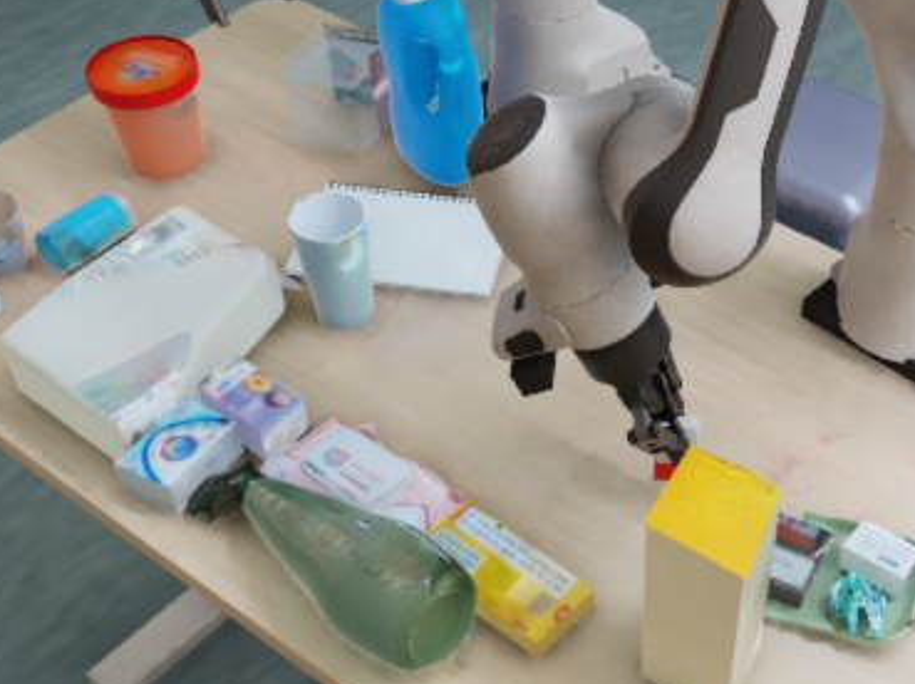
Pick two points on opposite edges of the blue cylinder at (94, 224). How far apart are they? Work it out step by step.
Actual span ≈ 10.1 cm
Endpoints: (42, 256), (128, 205)
Span in pixels = √((128 - 42)² + (256 - 205)²) = 100 px
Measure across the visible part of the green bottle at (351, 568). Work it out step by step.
Actual span ≈ 9.2 cm
Endpoints: (322, 614), (387, 515)
Span in pixels = √((387 - 322)² + (614 - 515)²) = 118 px
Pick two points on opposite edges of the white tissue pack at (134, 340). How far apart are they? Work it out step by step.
Actual span ≈ 24.2 cm
Endpoints: (50, 411), (249, 245)
Span in pixels = √((249 - 50)² + (411 - 245)²) = 259 px
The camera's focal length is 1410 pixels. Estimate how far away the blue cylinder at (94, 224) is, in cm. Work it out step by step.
Distance from the camera = focal length · actual span / span in pixels = 1410 · 10.1 / 100 = 142.4 cm
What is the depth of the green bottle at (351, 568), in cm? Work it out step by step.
Distance from the camera = focal length · actual span / span in pixels = 1410 · 9.2 / 118 = 109.9 cm
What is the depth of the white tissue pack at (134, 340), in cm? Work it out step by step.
Distance from the camera = focal length · actual span / span in pixels = 1410 · 24.2 / 259 = 131.7 cm
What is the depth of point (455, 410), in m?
1.319
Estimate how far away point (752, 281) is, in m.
1.438
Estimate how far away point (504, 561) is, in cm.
117.3
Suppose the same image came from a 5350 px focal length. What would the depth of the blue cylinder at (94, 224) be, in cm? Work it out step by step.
Distance from the camera = focal length · actual span / span in pixels = 5350 · 10.1 / 100 = 540.4 cm
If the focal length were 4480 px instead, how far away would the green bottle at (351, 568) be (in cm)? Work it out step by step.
Distance from the camera = focal length · actual span / span in pixels = 4480 · 9.2 / 118 = 349.3 cm
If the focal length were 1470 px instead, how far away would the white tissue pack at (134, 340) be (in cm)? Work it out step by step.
Distance from the camera = focal length · actual span / span in pixels = 1470 · 24.2 / 259 = 137.4 cm
